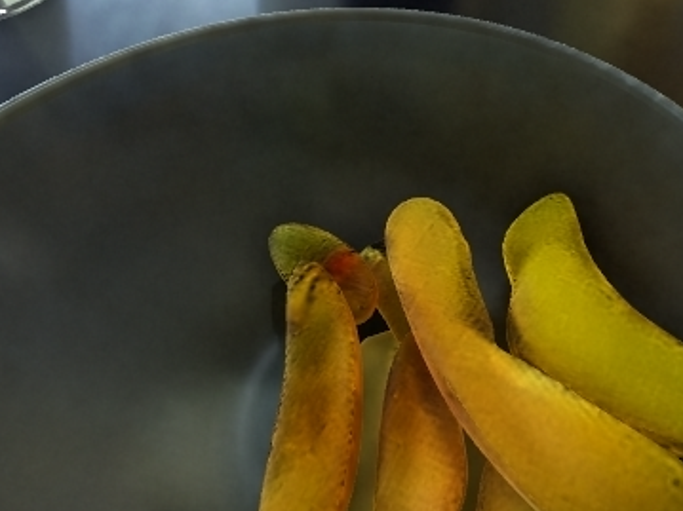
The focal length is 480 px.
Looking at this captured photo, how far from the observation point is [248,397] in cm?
13.0

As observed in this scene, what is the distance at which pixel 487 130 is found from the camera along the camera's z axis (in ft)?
0.388

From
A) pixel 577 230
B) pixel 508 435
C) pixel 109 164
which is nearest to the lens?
pixel 508 435

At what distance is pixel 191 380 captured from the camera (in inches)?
5.00

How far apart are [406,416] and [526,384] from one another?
25mm

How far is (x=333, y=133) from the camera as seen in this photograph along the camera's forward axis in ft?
0.435

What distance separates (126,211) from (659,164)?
117 millimetres

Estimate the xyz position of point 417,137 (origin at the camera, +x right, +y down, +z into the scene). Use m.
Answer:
(0.022, -0.033, 0.129)

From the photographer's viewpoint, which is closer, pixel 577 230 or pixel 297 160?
pixel 577 230

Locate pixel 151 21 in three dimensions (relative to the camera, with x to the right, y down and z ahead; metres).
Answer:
(-0.094, -0.123, 0.263)

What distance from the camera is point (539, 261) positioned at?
0.094 meters

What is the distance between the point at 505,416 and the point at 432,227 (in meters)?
0.039

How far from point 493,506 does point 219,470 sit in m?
0.065

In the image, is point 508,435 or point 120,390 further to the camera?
point 120,390

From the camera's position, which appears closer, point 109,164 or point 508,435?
point 508,435

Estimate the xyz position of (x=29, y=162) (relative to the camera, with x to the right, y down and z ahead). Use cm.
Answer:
(-5.6, -1.9, 10.3)

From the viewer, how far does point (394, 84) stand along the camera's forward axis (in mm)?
121

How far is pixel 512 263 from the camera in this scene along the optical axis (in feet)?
0.318

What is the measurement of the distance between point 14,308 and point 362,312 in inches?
2.56

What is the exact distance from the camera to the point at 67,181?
4.33 inches

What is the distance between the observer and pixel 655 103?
3.10 inches

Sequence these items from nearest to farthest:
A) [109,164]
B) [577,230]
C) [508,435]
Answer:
[508,435], [577,230], [109,164]

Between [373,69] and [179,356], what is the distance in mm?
85
